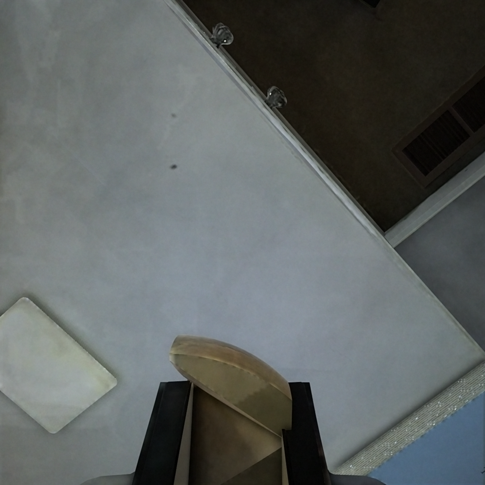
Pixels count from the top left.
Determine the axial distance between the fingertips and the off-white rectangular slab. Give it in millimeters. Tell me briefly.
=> About 79 mm along the axis.
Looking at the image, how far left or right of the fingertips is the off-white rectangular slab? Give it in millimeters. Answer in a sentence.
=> My estimate is 83 mm to the left.
